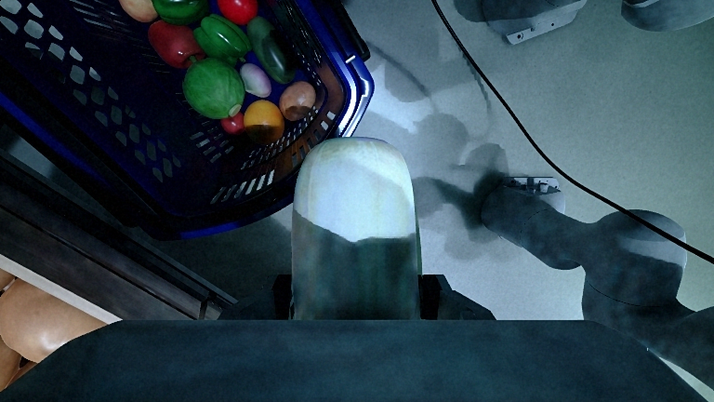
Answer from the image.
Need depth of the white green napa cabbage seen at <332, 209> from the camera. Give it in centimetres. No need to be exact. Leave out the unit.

12

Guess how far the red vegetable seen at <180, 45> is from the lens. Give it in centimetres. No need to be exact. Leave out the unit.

49

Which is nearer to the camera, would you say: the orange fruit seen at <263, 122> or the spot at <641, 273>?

spot at <641, 273>

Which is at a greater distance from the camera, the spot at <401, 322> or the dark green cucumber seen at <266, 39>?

dark green cucumber seen at <266, 39>

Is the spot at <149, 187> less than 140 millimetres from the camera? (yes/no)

no

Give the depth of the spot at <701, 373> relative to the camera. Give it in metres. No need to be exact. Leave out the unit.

0.34

